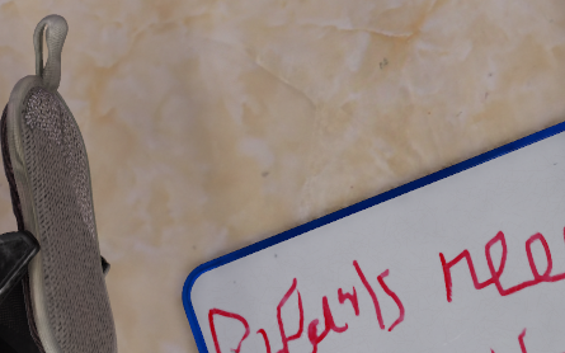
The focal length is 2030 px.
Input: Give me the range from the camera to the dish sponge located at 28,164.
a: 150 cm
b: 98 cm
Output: b
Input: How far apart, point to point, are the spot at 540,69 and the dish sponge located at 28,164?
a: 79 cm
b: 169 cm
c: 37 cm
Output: c
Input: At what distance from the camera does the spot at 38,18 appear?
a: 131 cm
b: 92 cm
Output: a
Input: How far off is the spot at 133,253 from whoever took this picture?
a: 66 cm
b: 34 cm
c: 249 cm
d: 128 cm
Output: d
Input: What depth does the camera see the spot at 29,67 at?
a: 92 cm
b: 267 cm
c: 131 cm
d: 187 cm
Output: c
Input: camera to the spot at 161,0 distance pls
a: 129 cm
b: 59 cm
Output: a
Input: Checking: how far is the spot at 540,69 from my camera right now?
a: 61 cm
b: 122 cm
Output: b
